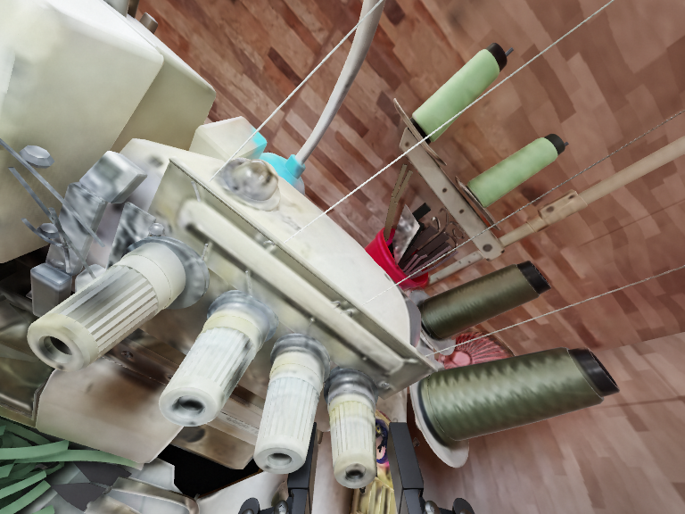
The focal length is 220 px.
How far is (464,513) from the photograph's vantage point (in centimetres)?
6.9

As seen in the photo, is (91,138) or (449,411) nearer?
(91,138)

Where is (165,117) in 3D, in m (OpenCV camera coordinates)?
(-0.073, -0.057, 0.091)

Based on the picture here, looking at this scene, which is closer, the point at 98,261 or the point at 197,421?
the point at 197,421

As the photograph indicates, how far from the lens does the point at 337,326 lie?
100 mm

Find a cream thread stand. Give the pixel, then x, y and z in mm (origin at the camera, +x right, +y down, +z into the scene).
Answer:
[437, 183], at (146, -113, 343)

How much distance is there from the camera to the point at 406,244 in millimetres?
306

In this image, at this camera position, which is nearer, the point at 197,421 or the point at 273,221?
the point at 197,421

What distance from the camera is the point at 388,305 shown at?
14.7 cm

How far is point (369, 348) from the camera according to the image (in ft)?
0.344

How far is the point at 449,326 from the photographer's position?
34.9cm

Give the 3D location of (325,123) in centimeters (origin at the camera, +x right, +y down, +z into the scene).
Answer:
(-1.1, -9.1, 15.2)

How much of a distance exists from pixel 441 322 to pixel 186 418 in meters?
0.357

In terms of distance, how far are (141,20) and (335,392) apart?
20.6 cm

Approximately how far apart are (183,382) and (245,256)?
4.3 centimetres

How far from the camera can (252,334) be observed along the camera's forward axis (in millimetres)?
84

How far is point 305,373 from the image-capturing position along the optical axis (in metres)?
0.089

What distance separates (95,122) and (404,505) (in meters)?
0.155

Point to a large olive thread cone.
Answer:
[478,307]
